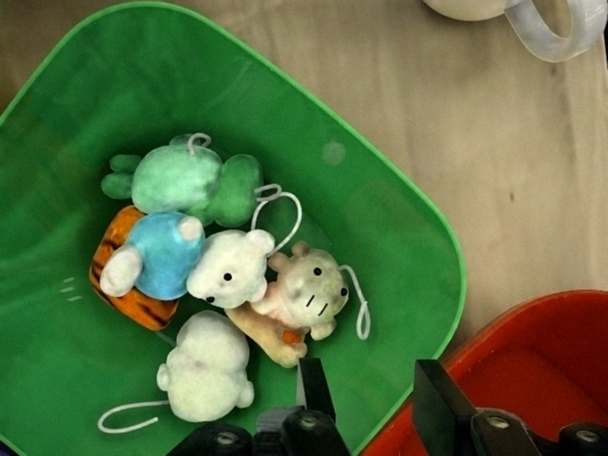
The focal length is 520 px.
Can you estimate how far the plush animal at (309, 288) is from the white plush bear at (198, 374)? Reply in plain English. Straight-line distance, the white plush bear at (198, 374) to the plush animal at (309, 288): 71 mm.
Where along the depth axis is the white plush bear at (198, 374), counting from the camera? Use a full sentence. The white plush bear at (198, 374) lies at roughly 254 mm from the camera.
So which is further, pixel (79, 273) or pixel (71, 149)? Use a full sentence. Of the two, pixel (79, 273) and pixel (71, 149), the farther is pixel (79, 273).
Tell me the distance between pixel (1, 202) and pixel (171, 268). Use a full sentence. As the crow flies, pixel (1, 202) to pixel (171, 268) is 84 mm.
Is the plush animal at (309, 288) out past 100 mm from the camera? Yes.
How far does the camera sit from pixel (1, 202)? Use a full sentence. The distance between the camera and pixel (1, 202) comes out to 233 mm.
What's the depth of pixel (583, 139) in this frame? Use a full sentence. Relative to the camera, pixel (583, 139) sits at a depth of 275 mm.
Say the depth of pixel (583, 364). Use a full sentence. The range from the camera to pixel (583, 364) is 273 mm.
